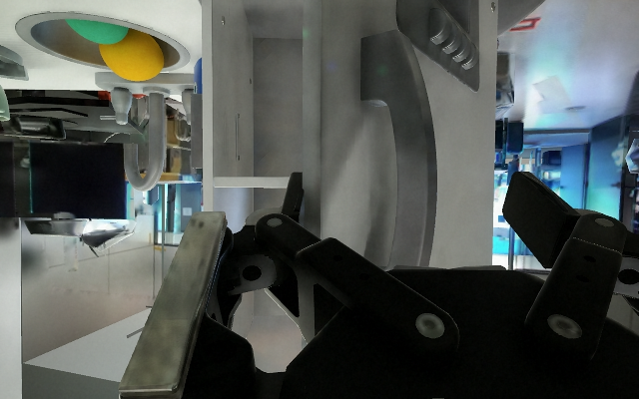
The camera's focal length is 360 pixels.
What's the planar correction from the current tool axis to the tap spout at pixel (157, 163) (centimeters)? The in-plane displacement from the gripper axis to the tap spout at pixel (157, 163) amounts to 28.1 cm to the left and 13.5 cm down.
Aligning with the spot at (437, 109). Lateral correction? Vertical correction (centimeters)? In the plane perpendicular to the gripper's axis, the tool must move to align with the spot at (437, 109) by 3.1 cm to the right and 1.4 cm up.
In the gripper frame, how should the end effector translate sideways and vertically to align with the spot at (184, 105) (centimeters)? In the gripper frame, pointing the fingers straight at the spot at (184, 105) calls for a shift of 24.3 cm to the left and 6.2 cm down.
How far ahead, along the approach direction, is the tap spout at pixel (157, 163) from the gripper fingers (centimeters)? In the pointing direction, the distance still to close between the jaws and the tap spout at pixel (157, 163) is 31.7 cm.
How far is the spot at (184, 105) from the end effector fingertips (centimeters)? The distance from the fingertips to the spot at (184, 105) is 43.6 cm.
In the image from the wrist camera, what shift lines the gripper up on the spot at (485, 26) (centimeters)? Aligning the claw with the spot at (485, 26) in the end effector's frame takes 9.1 cm to the right and 5.2 cm up.
